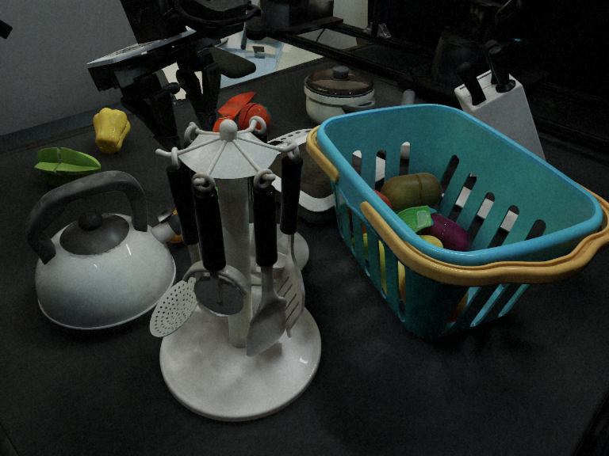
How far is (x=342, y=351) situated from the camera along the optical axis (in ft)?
1.31

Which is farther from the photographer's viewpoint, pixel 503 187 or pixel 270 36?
pixel 270 36

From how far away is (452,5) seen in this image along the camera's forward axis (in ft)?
3.18

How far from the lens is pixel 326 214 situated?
0.51 meters

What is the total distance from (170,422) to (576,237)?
1.090 ft

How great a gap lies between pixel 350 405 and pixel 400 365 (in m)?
0.06

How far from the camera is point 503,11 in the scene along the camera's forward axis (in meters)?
0.74

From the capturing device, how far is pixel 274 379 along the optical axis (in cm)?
36.4

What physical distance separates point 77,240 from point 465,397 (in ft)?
1.15

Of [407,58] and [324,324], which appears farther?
[407,58]

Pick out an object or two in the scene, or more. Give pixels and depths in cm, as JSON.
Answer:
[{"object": "teal basket", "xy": [329, 145], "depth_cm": 42.1}, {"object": "toy slotted turner", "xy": [290, 290], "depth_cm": 37.5}, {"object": "toy kitchen utensil", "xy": [211, 285], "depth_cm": 30.6}, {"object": "kettle", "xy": [92, 238], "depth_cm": 38.9}]

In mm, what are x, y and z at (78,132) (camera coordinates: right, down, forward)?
(-353, -149, 705)

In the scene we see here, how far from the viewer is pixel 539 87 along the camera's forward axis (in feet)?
2.92

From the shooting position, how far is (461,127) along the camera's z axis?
49.1cm

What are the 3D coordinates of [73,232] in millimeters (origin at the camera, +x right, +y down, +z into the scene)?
(-201, 4, 394)

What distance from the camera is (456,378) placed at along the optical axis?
0.38 metres

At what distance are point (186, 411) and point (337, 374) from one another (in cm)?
12.4

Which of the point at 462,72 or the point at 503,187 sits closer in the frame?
the point at 503,187
